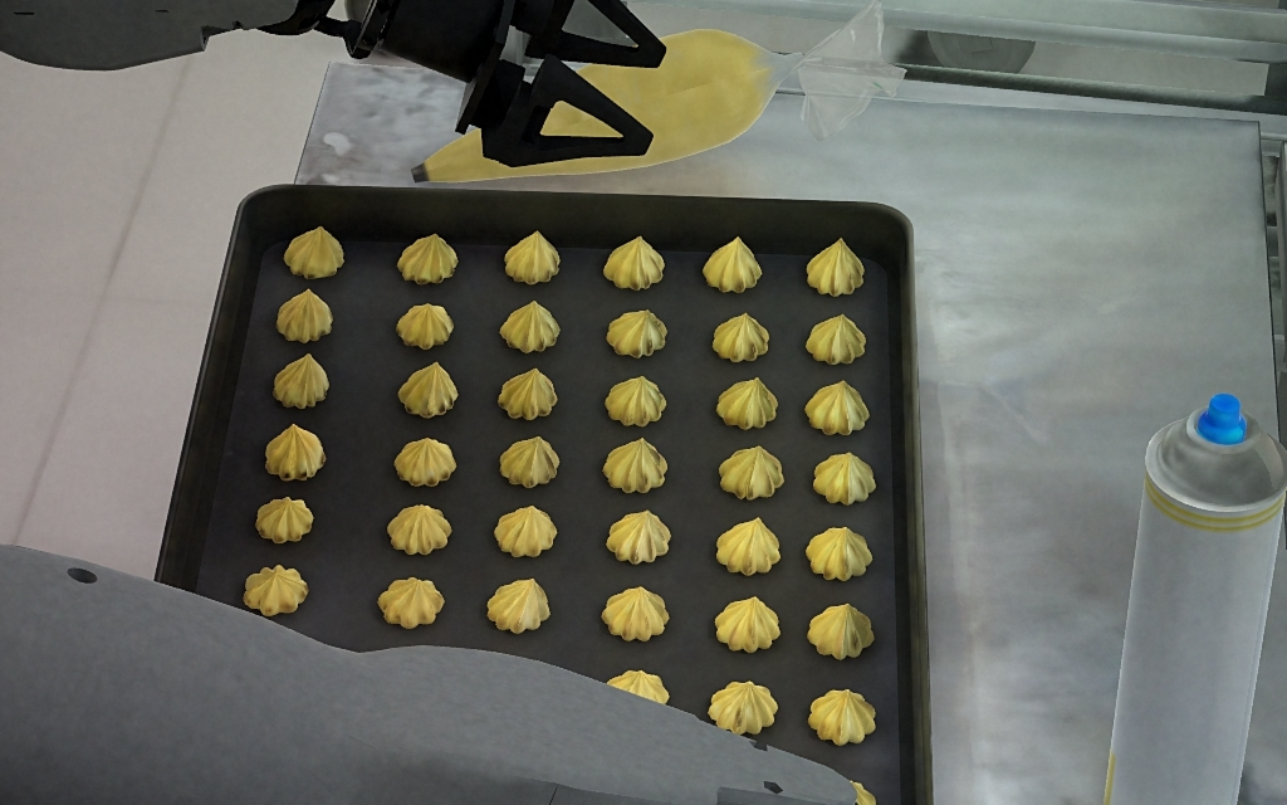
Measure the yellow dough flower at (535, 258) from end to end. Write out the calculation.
Real span ≈ 3.1 cm
Edges: (514, 280), (550, 244)
Apparent span = √((550 - 514)² + (280 - 244)²) = 51 px
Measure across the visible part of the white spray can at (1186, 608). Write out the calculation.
Real span ≈ 6.4 cm
Edges: (1128, 601), (1265, 618)
Apparent span = √((1265 - 1128)² + (618 - 601)²) = 138 px
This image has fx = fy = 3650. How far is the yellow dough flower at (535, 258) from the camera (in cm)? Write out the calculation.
Depth = focal length · real span / apparent span = 3650 · 3.1 / 51 = 221.9 cm
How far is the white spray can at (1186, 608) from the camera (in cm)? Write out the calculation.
Depth = focal length · real span / apparent span = 3650 · 6.4 / 138 = 169.3 cm
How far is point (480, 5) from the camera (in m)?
2.00
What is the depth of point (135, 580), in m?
1.23
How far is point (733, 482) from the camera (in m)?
1.99
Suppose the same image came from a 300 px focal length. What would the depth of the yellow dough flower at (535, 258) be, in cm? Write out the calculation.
Depth = focal length · real span / apparent span = 300 · 3.1 / 51 = 18.2 cm
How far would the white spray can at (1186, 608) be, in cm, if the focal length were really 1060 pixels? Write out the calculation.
Depth = focal length · real span / apparent span = 1060 · 6.4 / 138 = 49.2 cm
